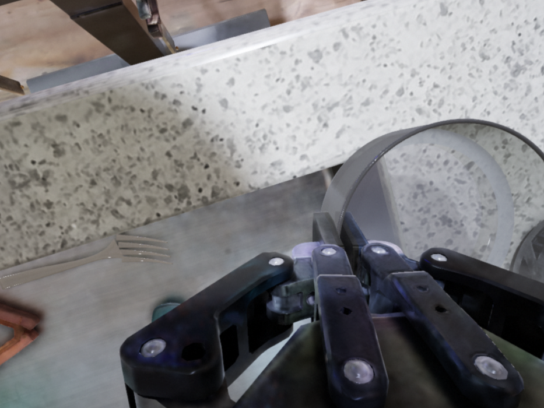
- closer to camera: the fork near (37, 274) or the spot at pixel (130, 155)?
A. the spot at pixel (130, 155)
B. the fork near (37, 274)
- A
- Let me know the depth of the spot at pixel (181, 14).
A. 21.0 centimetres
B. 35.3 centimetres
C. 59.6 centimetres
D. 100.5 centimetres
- D
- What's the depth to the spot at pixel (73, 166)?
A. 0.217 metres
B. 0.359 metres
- A
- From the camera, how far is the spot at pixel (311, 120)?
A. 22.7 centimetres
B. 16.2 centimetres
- A
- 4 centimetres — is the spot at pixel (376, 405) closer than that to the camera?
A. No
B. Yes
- A
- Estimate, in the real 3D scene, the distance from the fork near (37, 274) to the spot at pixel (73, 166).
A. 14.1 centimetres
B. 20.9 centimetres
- B
